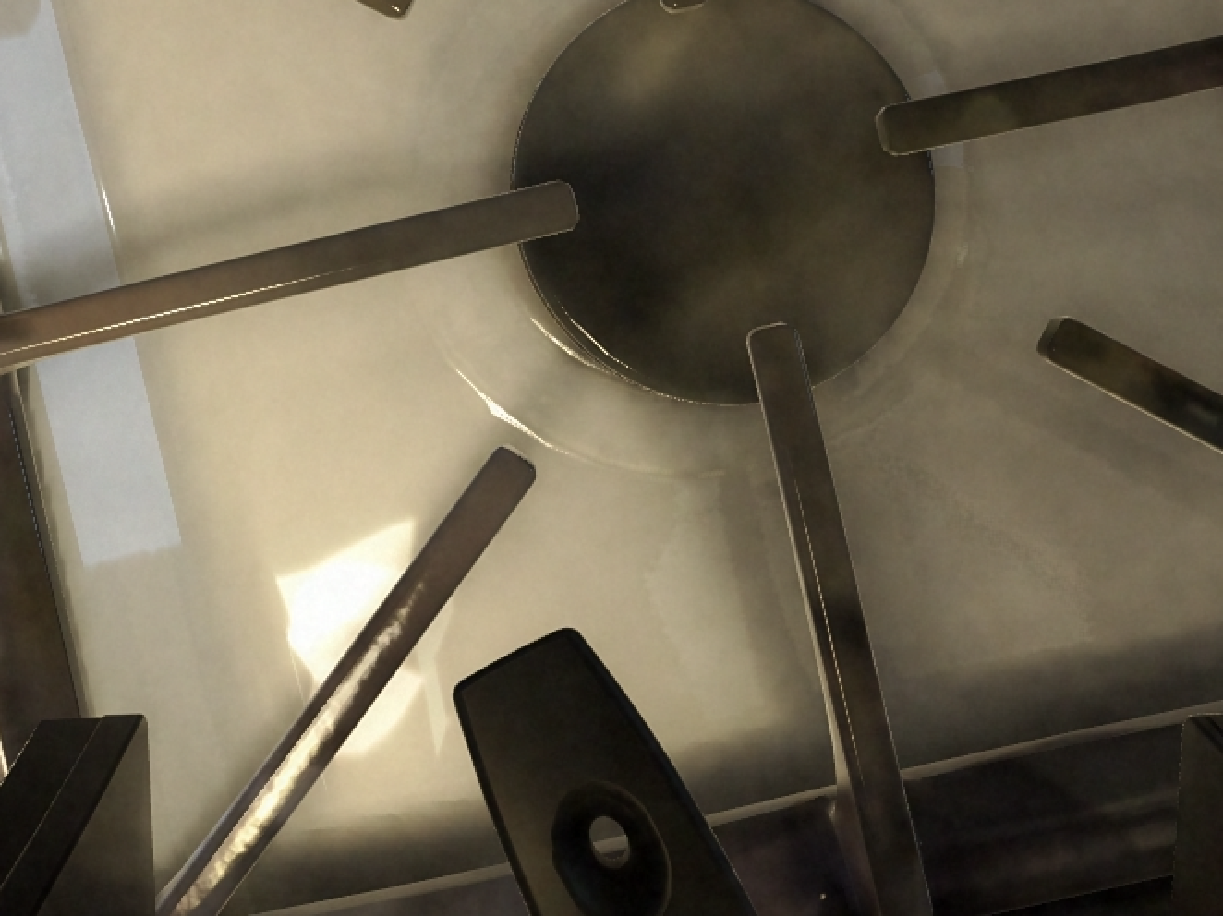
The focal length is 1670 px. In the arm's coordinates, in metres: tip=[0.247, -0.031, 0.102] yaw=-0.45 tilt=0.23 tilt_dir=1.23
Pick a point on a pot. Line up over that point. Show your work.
Pot: at (669, 913)
Where the gripper would land: (598, 541)
Error right in the image ~ 0.005 m
Error up in the image ~ -0.026 m
Image right, in the arm's axes = (cos(yaw), sin(yaw)) = (cos(-0.45), sin(-0.45)) = (0.900, -0.435)
Image up, in the arm's axes = (-sin(yaw), cos(yaw)) = (0.435, 0.900)
Move = error right * image right + error up * image up = 0.005 * (0.900, -0.435) + (-0.026) * (0.435, 0.900) = (-0.007, -0.026) m
Goal = tip + move = (0.247, -0.031) + (-0.007, -0.026) = (0.240, -0.057) m
Distance to move = sqrt((-0.007)**2 + (-0.026)**2) = 0.027 m
Lined up to begin with (within 0.02 m)? 0.027 >= 0.02, so no
